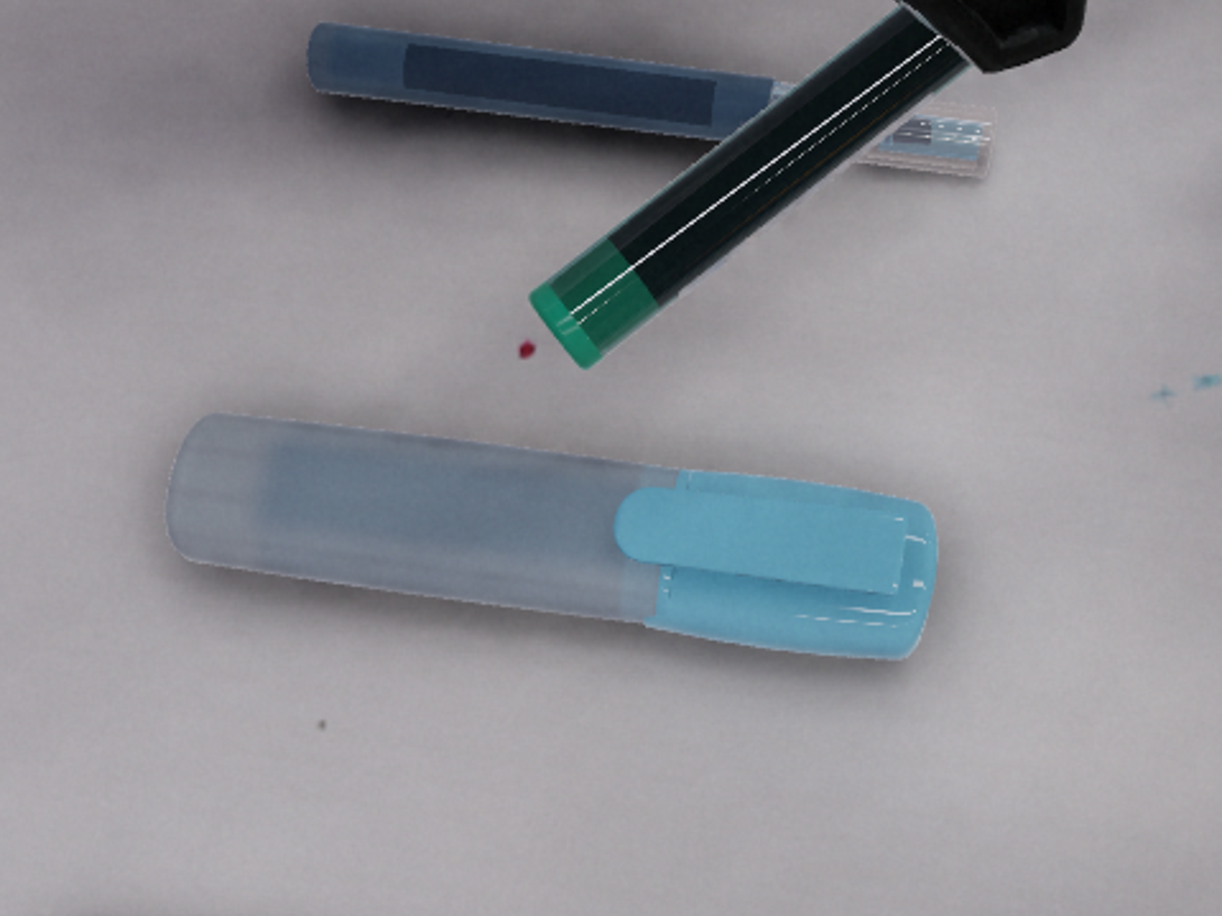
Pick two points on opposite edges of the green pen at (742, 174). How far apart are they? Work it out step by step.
True span ≈ 1.1 cm
Opposite edges: (719, 145), (778, 221)
Apparent span = √((778 - 719)² + (221 - 145)²) = 96 px
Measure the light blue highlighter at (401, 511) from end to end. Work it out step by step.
True span ≈ 7.0 cm
Opposite edges: (168, 480), (614, 540)
Apparent span = √((614 - 168)² + (540 - 480)²) = 450 px
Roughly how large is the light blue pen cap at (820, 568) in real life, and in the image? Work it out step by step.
True span ≈ 4.6 cm
Opposite edges: (615, 543), (933, 583)
Apparent span = √((933 - 615)² + (583 - 543)²) = 321 px
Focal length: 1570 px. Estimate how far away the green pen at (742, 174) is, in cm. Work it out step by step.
Depth = focal length × true span / apparent span = 1570 × 1.1 / 96 = 18.0 cm
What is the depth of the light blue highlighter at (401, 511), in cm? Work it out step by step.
Depth = focal length × true span / apparent span = 1570 × 7.0 / 450 = 24.4 cm
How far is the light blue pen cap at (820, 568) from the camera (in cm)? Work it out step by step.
Depth = focal length × true span / apparent span = 1570 × 4.6 / 321 = 22.5 cm
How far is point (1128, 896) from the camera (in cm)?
22.2
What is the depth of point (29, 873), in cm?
24.0
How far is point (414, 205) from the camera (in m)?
0.268
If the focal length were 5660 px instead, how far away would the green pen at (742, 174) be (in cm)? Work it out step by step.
Depth = focal length × true span / apparent span = 5660 × 1.1 / 96 = 64.9 cm
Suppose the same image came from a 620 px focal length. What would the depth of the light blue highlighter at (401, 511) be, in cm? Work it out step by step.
Depth = focal length × true span / apparent span = 620 × 7.0 / 450 = 9.6 cm
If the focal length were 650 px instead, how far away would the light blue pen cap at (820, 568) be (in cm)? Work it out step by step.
Depth = focal length × true span / apparent span = 650 × 4.6 / 321 = 9.3 cm
